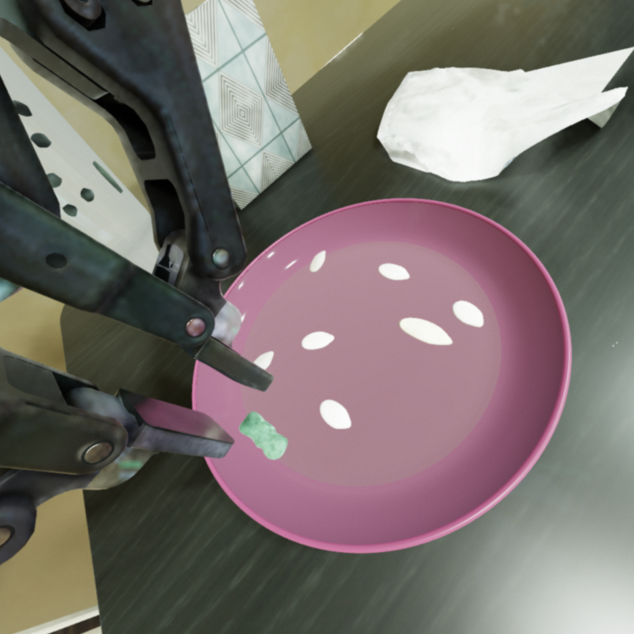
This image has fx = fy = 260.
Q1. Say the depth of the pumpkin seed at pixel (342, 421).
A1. 4.9 inches.

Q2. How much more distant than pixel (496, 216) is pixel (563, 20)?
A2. 3.3 inches.

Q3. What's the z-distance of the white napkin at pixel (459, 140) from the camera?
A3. 7.8 inches.

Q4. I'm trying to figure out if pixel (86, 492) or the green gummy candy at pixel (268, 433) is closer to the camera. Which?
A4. The green gummy candy at pixel (268, 433).

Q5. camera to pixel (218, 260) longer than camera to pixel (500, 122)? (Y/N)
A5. N.

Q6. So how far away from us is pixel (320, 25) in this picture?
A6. 16.7 inches.

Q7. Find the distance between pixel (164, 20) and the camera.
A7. 1.9 inches.

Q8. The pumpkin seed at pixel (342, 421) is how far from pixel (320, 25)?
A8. 23.6 inches.

